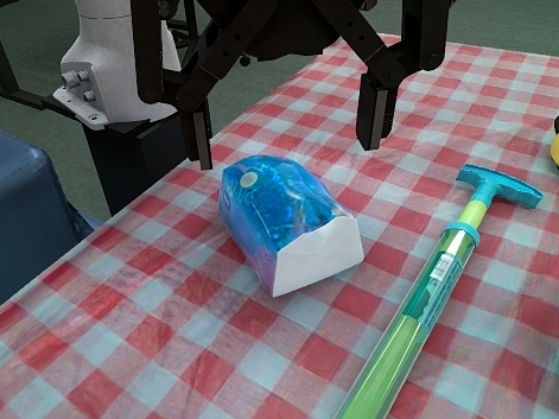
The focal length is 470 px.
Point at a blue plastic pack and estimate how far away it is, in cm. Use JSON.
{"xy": [274, 200], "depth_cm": 40.7}
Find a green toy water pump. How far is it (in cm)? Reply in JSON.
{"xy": [411, 335], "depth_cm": 33.6}
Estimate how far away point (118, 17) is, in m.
0.586
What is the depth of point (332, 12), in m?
0.203
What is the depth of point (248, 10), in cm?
19.9
